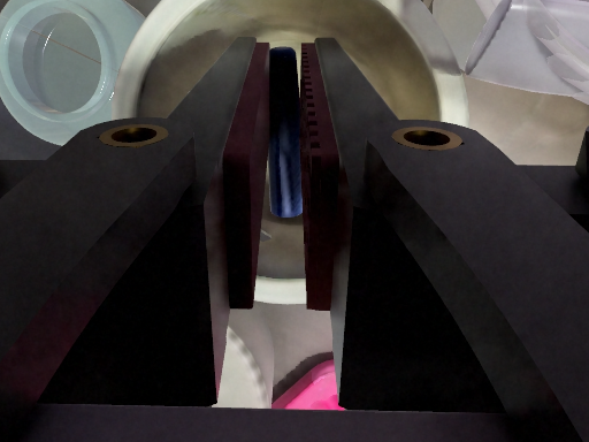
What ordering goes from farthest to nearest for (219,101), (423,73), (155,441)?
1. (423,73)
2. (219,101)
3. (155,441)

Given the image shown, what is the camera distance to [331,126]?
69mm

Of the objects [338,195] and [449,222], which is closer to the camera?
[449,222]

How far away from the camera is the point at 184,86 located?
15.6 cm

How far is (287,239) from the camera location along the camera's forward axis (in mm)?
169

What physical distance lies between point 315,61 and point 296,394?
0.442 feet

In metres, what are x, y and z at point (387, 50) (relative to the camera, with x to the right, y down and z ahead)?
(0.024, -0.044, 0.141)

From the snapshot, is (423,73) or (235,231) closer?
(235,231)

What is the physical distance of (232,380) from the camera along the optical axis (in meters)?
0.156

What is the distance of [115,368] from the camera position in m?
0.054

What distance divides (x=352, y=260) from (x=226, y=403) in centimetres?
12.1

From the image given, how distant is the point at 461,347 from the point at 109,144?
3.7cm

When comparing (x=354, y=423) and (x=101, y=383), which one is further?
(x=101, y=383)

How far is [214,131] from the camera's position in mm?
64

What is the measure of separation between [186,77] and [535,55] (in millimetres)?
95

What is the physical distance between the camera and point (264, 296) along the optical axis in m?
0.127

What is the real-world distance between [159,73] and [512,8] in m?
0.077

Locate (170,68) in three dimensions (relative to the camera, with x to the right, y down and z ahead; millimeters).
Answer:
(-31, -38, 135)

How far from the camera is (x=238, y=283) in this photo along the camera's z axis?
0.220 ft

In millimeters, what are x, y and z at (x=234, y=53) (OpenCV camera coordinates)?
(-12, -32, 104)

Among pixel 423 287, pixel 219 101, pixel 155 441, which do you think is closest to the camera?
pixel 155 441

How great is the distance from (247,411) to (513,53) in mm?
87

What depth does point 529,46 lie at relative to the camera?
0.093 meters
